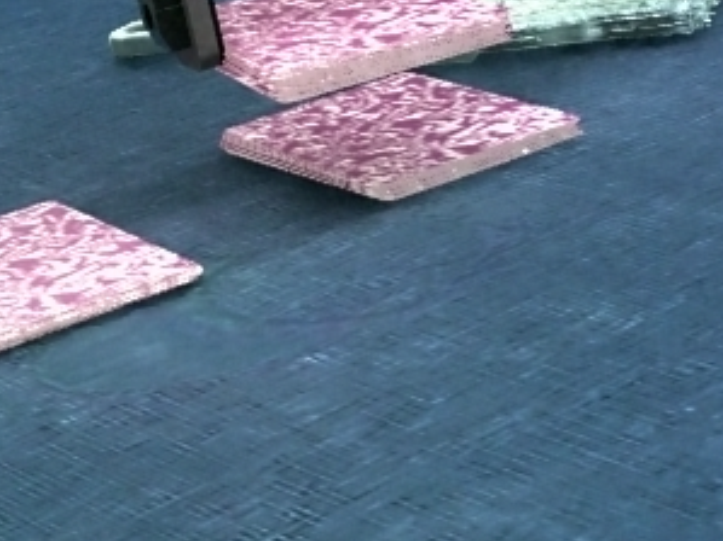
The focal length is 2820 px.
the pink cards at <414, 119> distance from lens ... 709 mm
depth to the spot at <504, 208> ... 639 mm
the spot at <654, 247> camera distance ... 593 mm
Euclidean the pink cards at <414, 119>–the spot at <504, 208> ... 76 mm
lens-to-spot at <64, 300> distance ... 623 mm
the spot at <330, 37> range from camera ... 657 mm
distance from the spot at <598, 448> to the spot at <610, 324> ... 62 mm
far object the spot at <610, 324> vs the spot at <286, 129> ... the spot at <286, 129>
